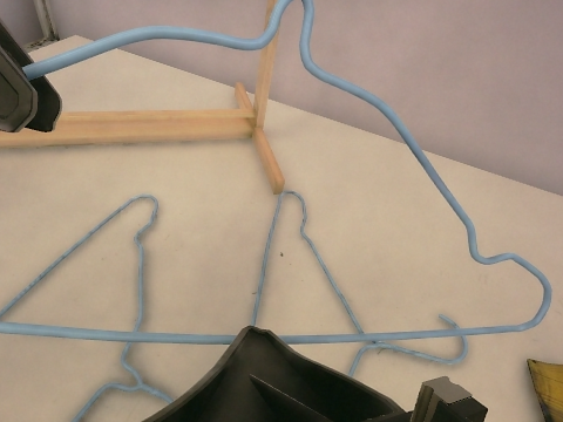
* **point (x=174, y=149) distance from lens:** 514mm
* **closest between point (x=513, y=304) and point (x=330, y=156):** Point (x=513, y=304)
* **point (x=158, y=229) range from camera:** 407mm
